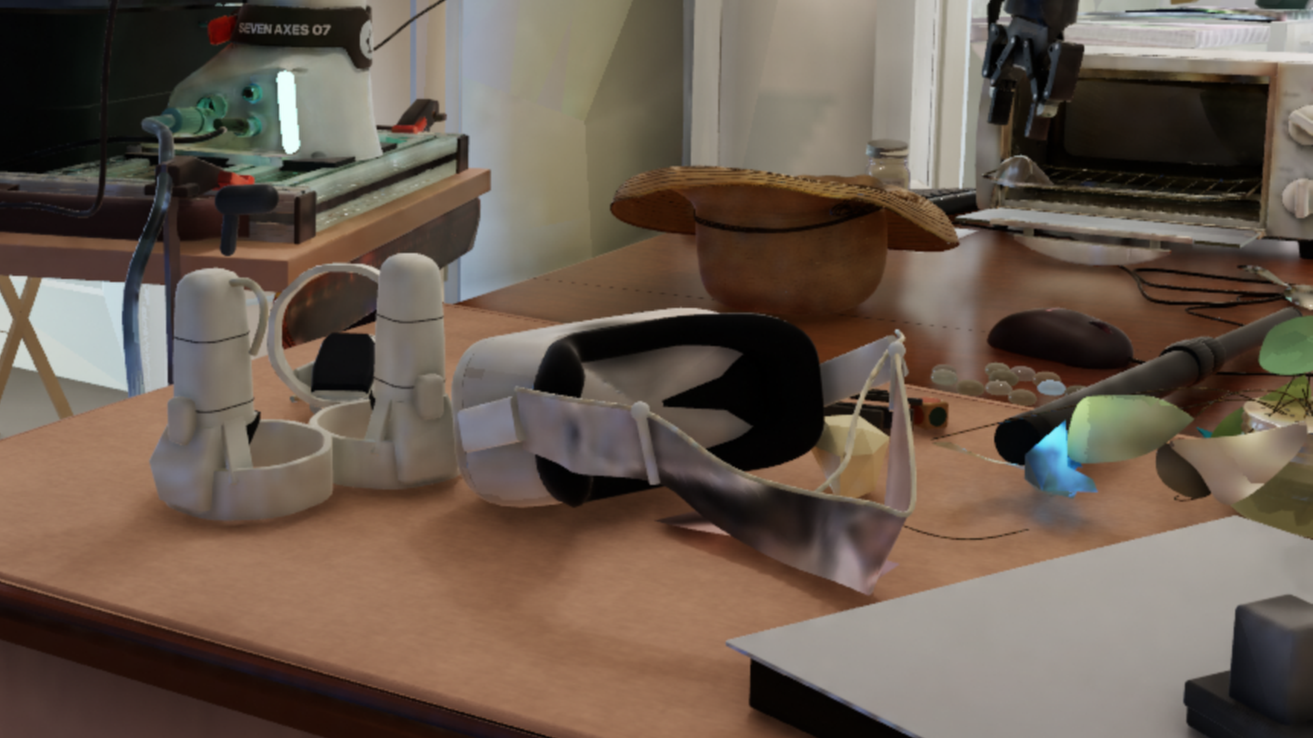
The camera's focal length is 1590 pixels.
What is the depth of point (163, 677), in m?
0.676
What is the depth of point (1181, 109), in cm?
187.2
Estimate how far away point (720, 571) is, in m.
0.760
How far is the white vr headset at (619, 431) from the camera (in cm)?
79.5
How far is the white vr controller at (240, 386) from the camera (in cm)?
81.5
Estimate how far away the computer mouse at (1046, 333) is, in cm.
115.5
